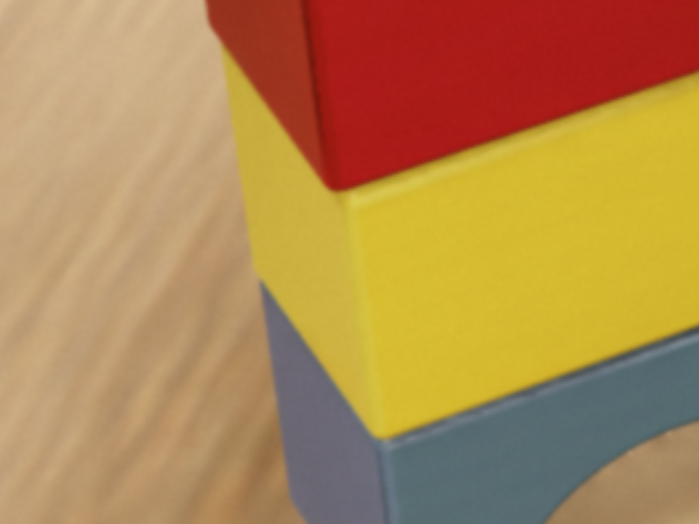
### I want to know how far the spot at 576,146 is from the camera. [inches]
17.8 inches

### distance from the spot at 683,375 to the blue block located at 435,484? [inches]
1.0 inches

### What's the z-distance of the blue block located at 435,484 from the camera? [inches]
18.4 inches

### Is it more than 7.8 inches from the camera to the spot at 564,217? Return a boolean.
true

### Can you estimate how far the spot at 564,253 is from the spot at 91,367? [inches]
4.8 inches

